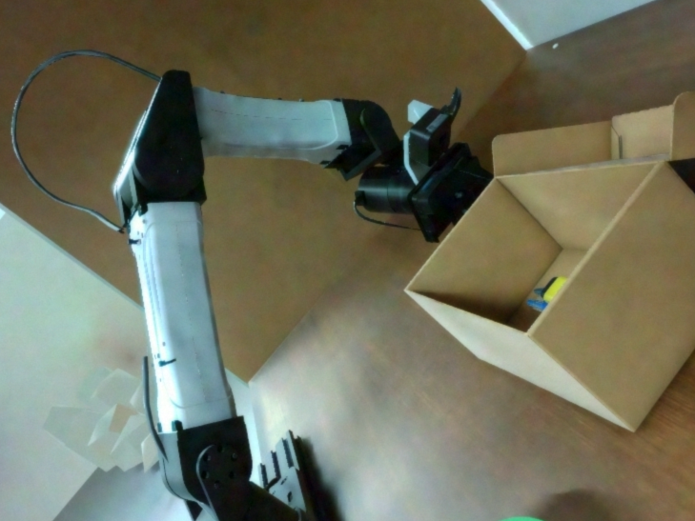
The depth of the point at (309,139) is 620 mm.
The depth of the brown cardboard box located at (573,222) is 482 mm.
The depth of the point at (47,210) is 946 mm.
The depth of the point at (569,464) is 370 mm.
